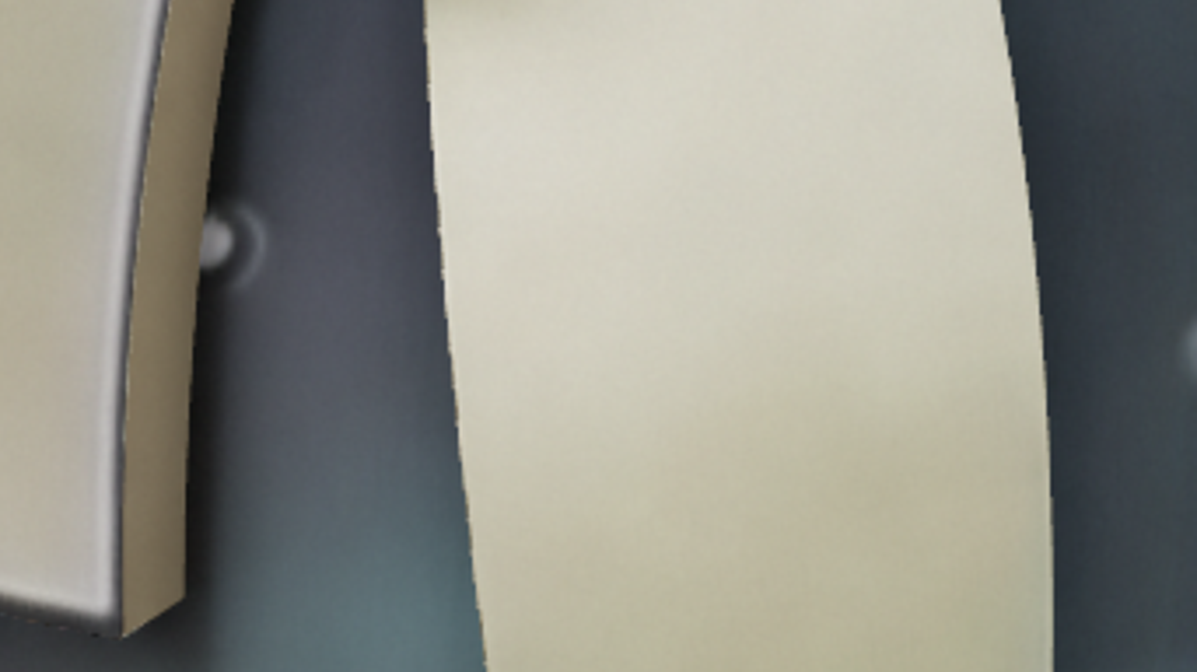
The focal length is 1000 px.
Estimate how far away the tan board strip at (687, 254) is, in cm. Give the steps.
True span ≈ 7.1 cm
Edges: (444, 277), (1032, 223)
Span in the image = sqrt((1032 - 444)^2 + (277 - 223)^2) = 590 px
Distance = focal length * true span / span in the image = 1000 * 7.1 / 590 = 12.0 cm
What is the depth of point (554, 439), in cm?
11.3
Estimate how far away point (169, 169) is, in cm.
12.0
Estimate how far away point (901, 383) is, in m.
0.11
